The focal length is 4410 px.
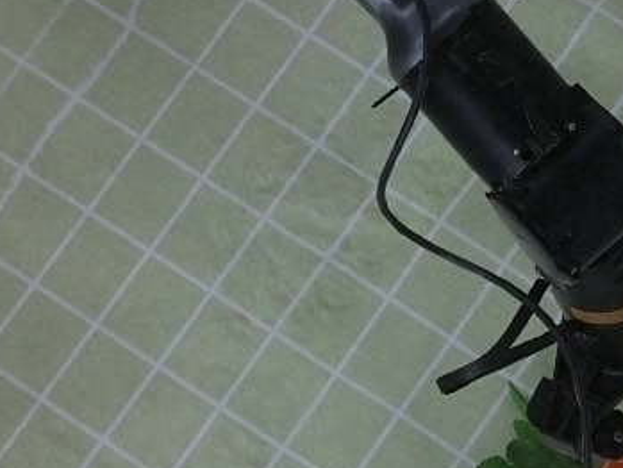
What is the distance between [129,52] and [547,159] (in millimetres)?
437

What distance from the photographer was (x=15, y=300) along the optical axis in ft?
7.48

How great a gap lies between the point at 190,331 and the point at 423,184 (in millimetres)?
143

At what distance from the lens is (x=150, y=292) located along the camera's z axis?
2276 millimetres

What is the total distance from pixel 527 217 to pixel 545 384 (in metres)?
0.19

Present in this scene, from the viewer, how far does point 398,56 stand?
6.365 feet

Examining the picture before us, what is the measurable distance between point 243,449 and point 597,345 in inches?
10.24

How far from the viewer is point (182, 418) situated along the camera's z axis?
88.69 inches

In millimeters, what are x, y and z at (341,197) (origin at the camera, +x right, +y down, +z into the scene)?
(16, -19, 2282)

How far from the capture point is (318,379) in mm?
2254

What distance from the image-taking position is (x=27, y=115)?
2.31 metres

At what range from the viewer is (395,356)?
7.383 ft

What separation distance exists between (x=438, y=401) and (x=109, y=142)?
0.22m

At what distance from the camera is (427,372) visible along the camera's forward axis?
224.7 cm

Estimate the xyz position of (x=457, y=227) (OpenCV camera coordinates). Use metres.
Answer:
(0.075, -0.003, 2.267)

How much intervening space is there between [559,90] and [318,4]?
1.303 feet

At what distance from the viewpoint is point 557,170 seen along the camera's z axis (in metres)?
1.93

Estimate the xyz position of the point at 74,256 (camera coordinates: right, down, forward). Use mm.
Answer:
(-123, 12, 2285)
